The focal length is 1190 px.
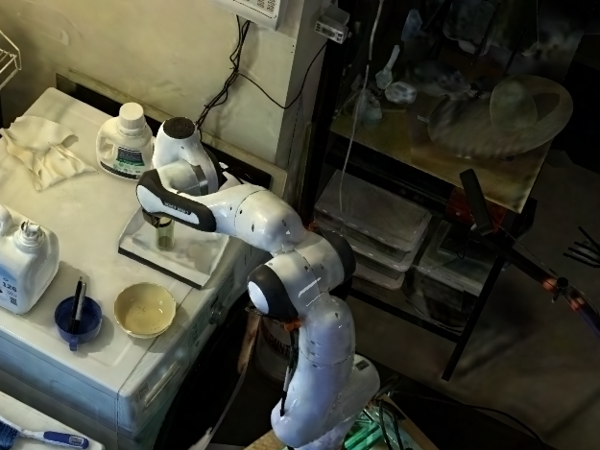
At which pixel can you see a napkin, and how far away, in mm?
(61, 158), 2982 mm

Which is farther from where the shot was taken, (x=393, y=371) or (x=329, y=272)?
(x=393, y=371)

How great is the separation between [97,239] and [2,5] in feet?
2.491

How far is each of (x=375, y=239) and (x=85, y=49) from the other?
1.036 metres

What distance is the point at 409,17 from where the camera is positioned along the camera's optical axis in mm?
2893

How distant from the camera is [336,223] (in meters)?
3.631

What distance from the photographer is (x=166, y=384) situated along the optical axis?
2.792 meters

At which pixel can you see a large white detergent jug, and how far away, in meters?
(14,277), 2.620 meters

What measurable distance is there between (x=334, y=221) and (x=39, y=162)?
1.007 meters

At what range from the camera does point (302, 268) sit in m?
2.216

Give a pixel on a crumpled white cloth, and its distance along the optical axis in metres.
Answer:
[37, 138], 3.013 metres

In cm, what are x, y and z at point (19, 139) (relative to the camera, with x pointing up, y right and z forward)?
(21.8, -71.7, 303.0)

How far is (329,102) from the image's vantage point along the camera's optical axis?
3232 mm

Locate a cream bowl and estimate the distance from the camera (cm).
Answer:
[143,303], 277.7 cm

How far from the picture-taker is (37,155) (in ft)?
9.857

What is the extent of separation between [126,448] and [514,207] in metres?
1.197

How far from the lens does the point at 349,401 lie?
2.418 metres

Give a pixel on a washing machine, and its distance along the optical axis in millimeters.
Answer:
[182, 426], 2973 millimeters

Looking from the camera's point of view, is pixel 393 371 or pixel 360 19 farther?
pixel 393 371

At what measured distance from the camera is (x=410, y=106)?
3364 millimetres

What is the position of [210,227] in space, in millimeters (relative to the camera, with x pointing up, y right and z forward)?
(-6, -176, 2337)

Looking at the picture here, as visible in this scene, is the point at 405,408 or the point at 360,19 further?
the point at 405,408
